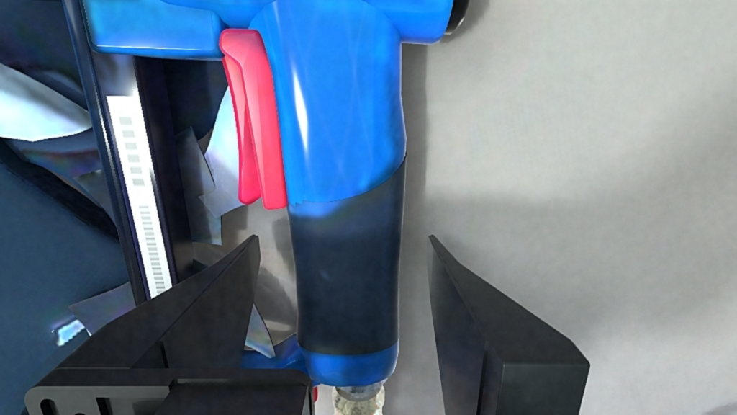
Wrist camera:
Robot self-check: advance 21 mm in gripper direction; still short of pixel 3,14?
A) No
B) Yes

A) No

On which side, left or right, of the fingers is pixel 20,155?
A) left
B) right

A) left

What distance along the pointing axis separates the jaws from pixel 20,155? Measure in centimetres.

0.7 cm

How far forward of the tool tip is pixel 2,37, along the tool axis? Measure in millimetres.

10 mm

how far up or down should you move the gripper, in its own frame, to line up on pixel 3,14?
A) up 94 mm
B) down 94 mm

A) up 94 mm

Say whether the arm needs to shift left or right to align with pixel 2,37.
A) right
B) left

B) left

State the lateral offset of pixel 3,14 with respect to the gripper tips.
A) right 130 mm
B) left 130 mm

B) left 130 mm

